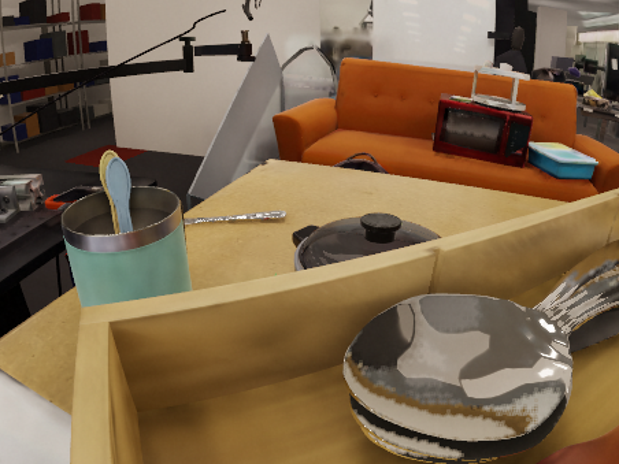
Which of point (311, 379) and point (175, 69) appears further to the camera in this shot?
point (175, 69)

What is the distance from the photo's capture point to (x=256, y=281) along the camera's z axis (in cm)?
11.2

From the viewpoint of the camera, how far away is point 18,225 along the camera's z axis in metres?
0.43

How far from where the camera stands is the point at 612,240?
0.20 metres

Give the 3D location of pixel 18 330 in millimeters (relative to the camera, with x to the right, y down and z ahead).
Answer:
(-254, 94, 286)

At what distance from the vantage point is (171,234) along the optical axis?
0.838ft

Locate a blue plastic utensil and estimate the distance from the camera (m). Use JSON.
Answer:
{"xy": [119, 197], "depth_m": 0.285}

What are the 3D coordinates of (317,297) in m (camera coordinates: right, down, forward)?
(0.002, 0.019, 0.115)

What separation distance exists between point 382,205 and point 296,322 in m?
0.46

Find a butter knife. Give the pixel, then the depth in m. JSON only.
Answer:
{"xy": [278, 216], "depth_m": 0.509}

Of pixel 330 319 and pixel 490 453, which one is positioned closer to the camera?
pixel 490 453

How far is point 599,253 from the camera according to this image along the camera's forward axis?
17.2cm

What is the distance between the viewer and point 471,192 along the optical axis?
62.2 centimetres

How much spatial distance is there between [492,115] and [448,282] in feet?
6.26

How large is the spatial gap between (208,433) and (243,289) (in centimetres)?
4.4

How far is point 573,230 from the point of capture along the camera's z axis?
0.553ft

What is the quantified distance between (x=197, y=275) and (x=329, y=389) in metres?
0.29

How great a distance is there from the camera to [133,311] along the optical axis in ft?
0.31

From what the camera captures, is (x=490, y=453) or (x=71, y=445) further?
(x=490, y=453)

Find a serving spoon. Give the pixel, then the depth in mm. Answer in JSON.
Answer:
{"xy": [423, 381], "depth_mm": 108}
